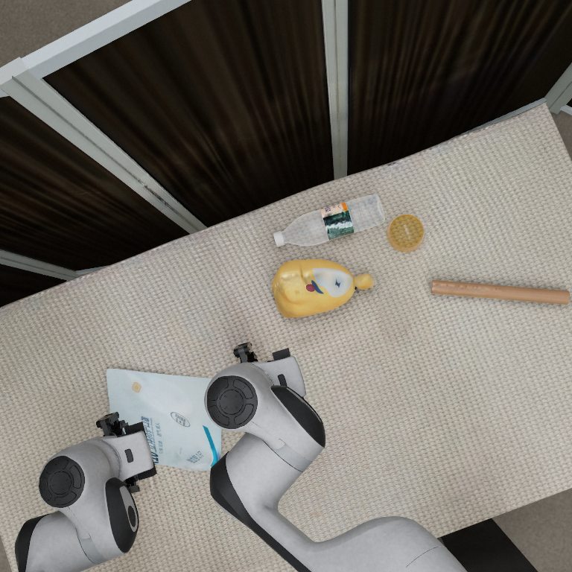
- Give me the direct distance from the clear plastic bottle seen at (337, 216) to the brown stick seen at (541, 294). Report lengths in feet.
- 1.4 feet.
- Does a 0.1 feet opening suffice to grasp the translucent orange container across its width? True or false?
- False.
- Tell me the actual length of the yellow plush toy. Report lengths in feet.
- 0.7 feet.
